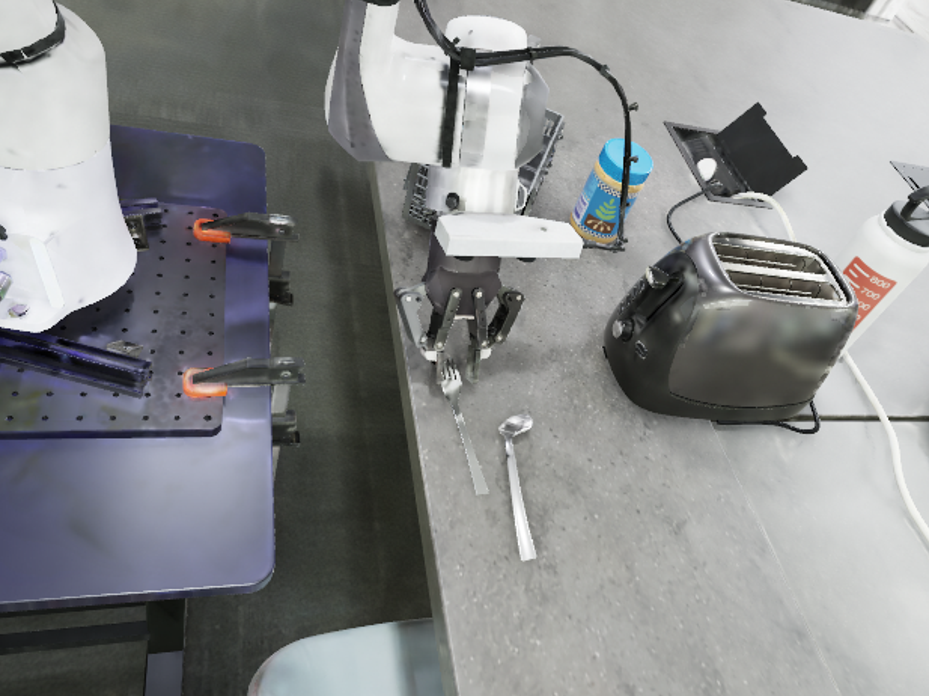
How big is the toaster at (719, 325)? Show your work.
Real span ≈ 26.9 cm
Edge pixels: (611, 314), (847, 340)
Span in the image = √((847 − 611)² + (340 − 314)²) = 237 px
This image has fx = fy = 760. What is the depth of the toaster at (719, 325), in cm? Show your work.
Depth = focal length × real span ÷ span in the image = 760 × 26.9 ÷ 237 = 86.3 cm
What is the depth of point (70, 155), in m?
0.584
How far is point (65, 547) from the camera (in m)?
0.591
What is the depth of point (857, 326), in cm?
100.7
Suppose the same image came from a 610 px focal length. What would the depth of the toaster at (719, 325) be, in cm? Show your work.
Depth = focal length × real span ÷ span in the image = 610 × 26.9 ÷ 237 = 69.2 cm
